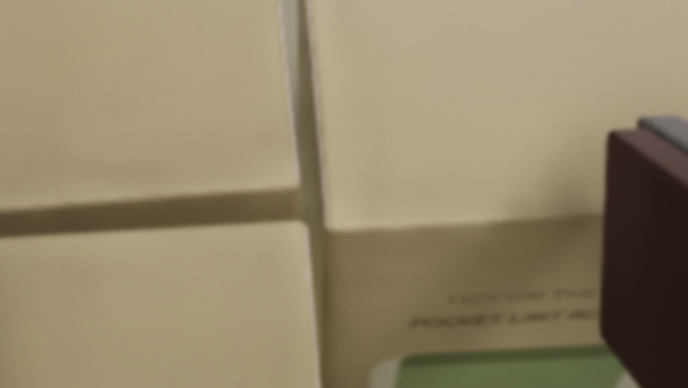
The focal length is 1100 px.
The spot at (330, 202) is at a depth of 4.4 in.
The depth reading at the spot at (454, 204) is 4.4 in.
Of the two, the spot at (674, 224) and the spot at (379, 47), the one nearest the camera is the spot at (674, 224).
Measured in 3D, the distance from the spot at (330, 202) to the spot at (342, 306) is 0.7 in.
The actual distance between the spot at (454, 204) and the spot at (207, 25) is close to 1.4 in.
